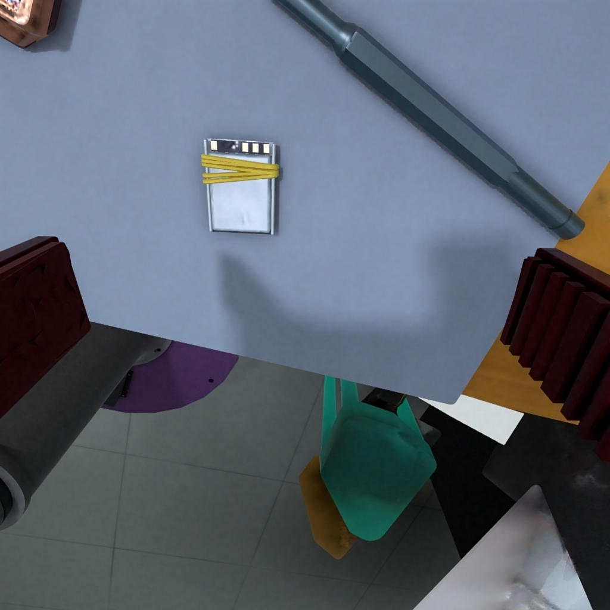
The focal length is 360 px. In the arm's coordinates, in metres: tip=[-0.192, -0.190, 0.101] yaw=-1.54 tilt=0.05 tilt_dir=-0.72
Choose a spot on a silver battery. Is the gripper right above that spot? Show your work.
Silver battery: pixel (257, 218)
Where the gripper would land: (296, 223)
Gap right in the image ≈ -0.015 m
Gap up in the image ≈ 0.003 m
Image right, in the arm's axes = (cos(yaw), sin(yaw)) = (cos(-1.54), sin(-1.54)) = (0.031, -1.000)
Image up, in the arm's axes = (-sin(yaw), cos(yaw)) = (1.000, 0.031)
Move = gap right · image right + gap up · image up = -0.015 · (0.031, -1.000) + 0.003 · (1.000, 0.031) = (0.003, 0.015) m
Goal = tip + move = (-0.192, -0.190) + (0.003, 0.015) = (-0.189, -0.175) m
Length of the move = √(0.003² + 0.015²) = 0.015 m
Lined up (within 0.02 m)? 0.015 < 0.02, so yes
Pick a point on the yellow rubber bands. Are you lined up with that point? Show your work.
Yellow rubber bands: pixel (263, 168)
Where the gripper would land: (296, 223)
Gap right in the image ≈ -0.011 m
Gap up in the image ≈ 0.019 m
Image right, in the arm's axes = (cos(yaw), sin(yaw)) = (cos(-1.54), sin(-1.54)) = (0.031, -1.000)
Image up, in the arm's axes = (-sin(yaw), cos(yaw)) = (1.000, 0.031)
Move = gap right · image right + gap up · image up = -0.011 · (0.031, -1.000) + 0.019 · (1.000, 0.031) = (0.019, 0.012) m
Goal = tip + move = (-0.192, -0.190) + (0.019, 0.012) = (-0.173, -0.178) m
Length of the move = √(0.019² + 0.012²) = 0.022 m
Lined up (within 0.02 m)? 0.022 ≥ 0.02, so no
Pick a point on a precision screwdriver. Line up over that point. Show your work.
Precision screwdriver: pixel (470, 138)
Where the gripper would land: (296, 223)
Gap right in the image ≈ 0.055 m
Gap up in the image ≈ 0.030 m
Image right, in the arm's axes = (cos(yaw), sin(yaw)) = (cos(-1.54), sin(-1.54)) = (0.031, -1.000)
Image up, in the arm's axes = (-sin(yaw), cos(yaw)) = (1.000, 0.031)
Move = gap right · image right + gap up · image up = 0.055 · (0.031, -1.000) + 0.030 · (1.000, 0.031) = (0.032, -0.054) m
Goal = tip + move = (-0.192, -0.190) + (0.032, -0.054) = (-0.160, -0.244) m
Length of the move = √(0.032² + (-0.054)²) = 0.063 m
Already lined up (within 0.02 m)? 0.063 ≥ 0.02, so no
